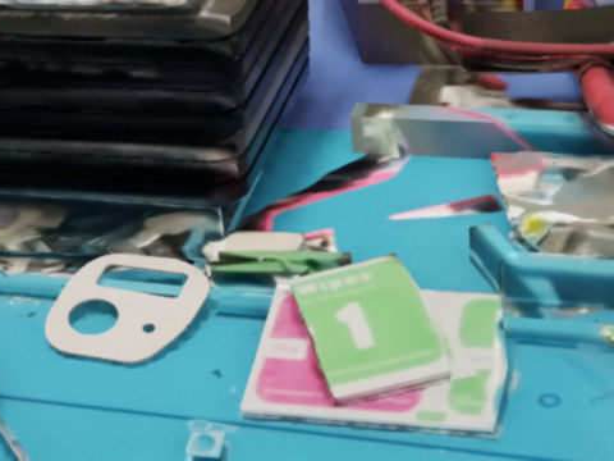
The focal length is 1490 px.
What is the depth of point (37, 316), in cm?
33.1
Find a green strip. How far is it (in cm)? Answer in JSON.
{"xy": [250, 268], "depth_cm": 32.3}
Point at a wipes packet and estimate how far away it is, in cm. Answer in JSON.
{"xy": [467, 346], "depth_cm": 29.8}
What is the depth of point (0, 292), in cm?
34.1
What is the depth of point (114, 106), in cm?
34.2
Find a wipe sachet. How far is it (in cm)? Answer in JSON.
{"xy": [361, 342], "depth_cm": 30.0}
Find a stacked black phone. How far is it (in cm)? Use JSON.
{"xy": [67, 77], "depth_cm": 34.1}
